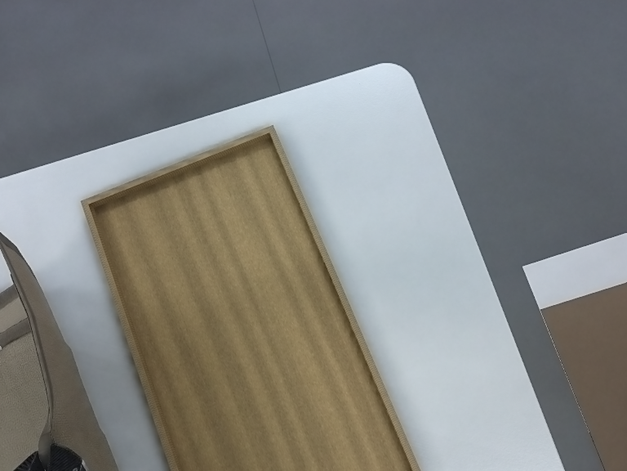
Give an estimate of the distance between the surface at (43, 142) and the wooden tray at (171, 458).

Roughly 1262 millimeters.

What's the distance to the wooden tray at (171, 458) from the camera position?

656 millimeters or so.

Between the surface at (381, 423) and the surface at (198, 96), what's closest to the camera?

That would be the surface at (381, 423).

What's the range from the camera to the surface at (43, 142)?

The camera is 1637 millimeters from the surface at (43, 142).

